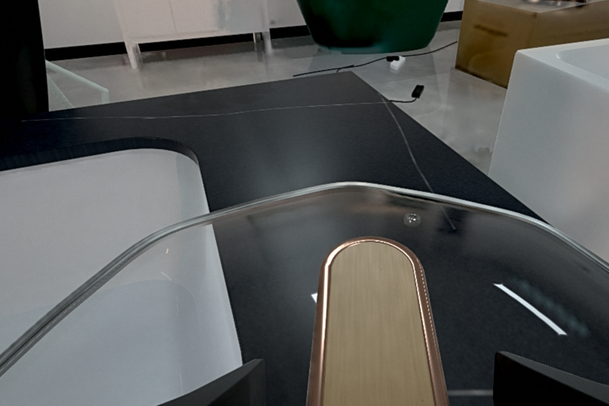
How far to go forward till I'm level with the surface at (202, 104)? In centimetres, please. 32.8 cm ahead.
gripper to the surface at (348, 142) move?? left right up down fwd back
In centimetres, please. To get to the surface at (348, 142): 0.9 cm left, 4.9 cm up and 25.5 cm forward.
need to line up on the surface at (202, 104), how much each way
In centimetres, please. Move the gripper 16.0 cm left and 8.4 cm up.
